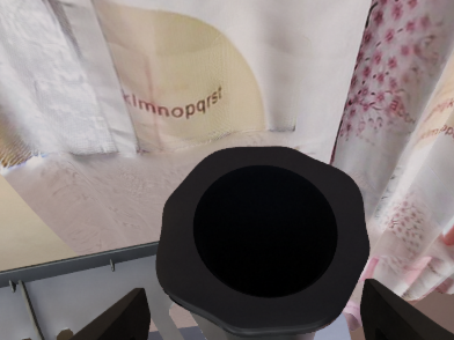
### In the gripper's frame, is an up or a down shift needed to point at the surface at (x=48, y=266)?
down

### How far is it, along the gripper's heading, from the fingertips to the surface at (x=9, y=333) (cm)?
around 3.2 centimetres

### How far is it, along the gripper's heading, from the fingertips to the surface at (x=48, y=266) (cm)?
around 5.2 centimetres

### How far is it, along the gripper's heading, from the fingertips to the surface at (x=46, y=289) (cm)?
around 5.0 centimetres

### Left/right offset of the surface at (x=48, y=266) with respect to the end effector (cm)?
10.0 centimetres left

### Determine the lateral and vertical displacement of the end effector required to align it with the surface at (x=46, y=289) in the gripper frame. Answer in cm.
10.3 centimetres left / 4.2 centimetres down

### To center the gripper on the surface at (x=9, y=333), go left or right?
left

